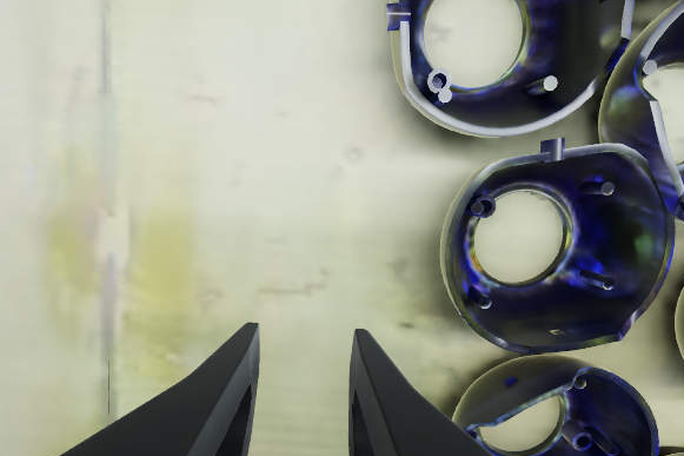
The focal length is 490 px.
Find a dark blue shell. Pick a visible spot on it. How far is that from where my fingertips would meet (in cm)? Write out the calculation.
Where the fingertips would meet: pixel (305, 345), depth ≈ 12.0 cm
Dark blue shell: pixel (610, 187), depth ≈ 15.0 cm
Forward = object depth - fingertip depth = 15.0 - 12.0 = 3.0 cm
Right of the fingertips ≈ 9.2 cm
Down from the fingertips ≈ -4.5 cm
Total distance = sqrt(forward^2 + right^2 + down^2) = sqrt(3.0^2 + 9.2^2 + (-4.5)^2) = 10.7 cm
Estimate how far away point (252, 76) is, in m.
0.162
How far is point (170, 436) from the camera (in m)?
0.064
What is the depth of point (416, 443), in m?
0.066
